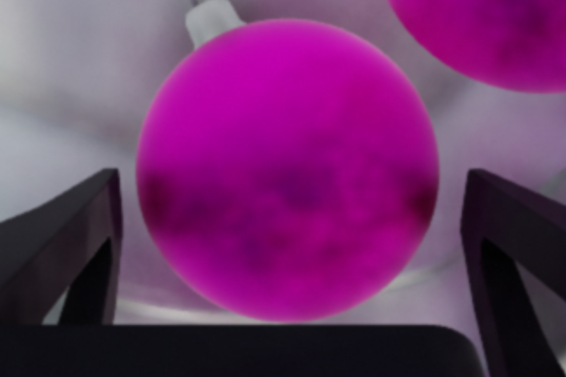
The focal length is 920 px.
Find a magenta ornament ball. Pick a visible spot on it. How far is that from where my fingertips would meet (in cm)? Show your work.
Where the fingertips would meet: at (292, 197), depth ≈ 17.6 cm
Magenta ornament ball: at (264, 157), depth ≈ 15.1 cm
Forward = object depth - fingertip depth = 15.1 - 17.6 = -2.5 cm
Right of the fingertips ≈ -0.6 cm
Down from the fingertips ≈ -0.8 cm
Distance = √(forward² + right² + down²) = √((-2.5)² + (-0.6)² + (-0.8)²) = 2.7 cm
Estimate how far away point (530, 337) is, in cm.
15.4
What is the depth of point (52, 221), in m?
0.130
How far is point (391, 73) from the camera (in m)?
0.165
